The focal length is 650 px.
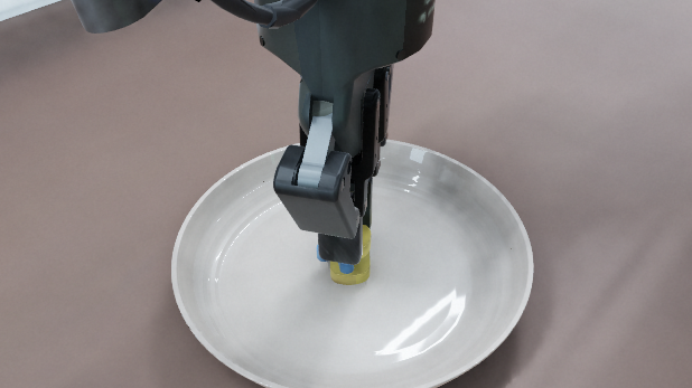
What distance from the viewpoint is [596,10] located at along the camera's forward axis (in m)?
0.64

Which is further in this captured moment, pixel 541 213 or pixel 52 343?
pixel 541 213

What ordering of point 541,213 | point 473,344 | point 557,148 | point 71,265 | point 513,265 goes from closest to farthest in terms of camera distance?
point 473,344
point 513,265
point 71,265
point 541,213
point 557,148

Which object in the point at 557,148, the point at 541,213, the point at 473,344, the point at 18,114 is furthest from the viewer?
the point at 18,114

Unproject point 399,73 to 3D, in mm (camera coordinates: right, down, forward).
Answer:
(45, -103, 558)

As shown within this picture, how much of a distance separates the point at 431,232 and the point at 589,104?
202 millimetres

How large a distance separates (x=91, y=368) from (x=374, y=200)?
0.20 m

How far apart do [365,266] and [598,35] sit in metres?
0.37

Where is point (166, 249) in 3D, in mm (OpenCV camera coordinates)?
(-111, 35, 404)

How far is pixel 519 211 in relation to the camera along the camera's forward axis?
42.4cm

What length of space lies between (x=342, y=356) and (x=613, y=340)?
0.472 feet

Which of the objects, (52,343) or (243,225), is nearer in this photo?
(52,343)

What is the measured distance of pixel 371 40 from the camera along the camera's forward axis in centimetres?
24.4

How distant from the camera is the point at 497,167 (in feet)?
1.51

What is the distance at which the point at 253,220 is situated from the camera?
0.41 metres

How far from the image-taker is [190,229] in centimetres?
38.0

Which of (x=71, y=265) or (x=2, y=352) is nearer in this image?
(x=2, y=352)

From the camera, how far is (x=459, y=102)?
52.2 centimetres

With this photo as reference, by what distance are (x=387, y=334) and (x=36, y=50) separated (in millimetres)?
450

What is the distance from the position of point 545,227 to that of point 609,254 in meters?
0.04

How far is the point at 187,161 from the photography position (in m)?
0.47

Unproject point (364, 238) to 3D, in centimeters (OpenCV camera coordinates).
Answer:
(1.0, 2.4, 35.7)

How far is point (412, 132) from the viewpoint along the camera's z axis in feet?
1.62
